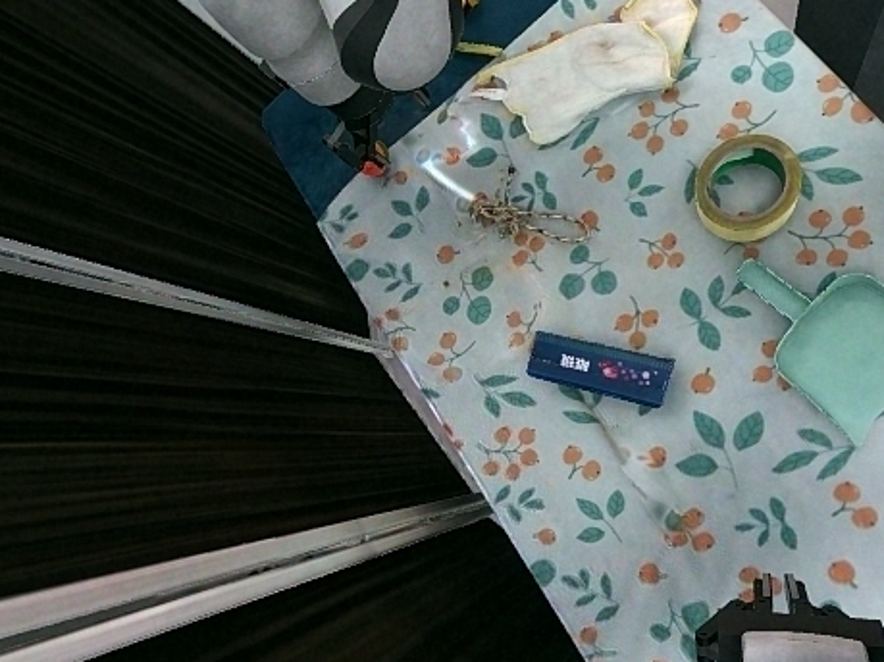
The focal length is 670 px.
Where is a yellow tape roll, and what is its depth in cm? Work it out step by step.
Position in the image: (738, 228)
Edges: (748, 135), (748, 240)
Apparent size = 240 - 135 = 105 px
Physical size ~ 10.9 cm
Depth = focal length * physical size / apparent size = 670 * 10.9 / 105 = 69.6 cm
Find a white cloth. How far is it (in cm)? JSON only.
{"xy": [646, 37], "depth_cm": 78.2}
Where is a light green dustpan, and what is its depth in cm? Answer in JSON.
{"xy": [861, 330], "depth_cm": 70.5}
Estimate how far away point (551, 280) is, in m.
0.84
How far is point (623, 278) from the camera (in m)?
0.81
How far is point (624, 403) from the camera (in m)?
0.80
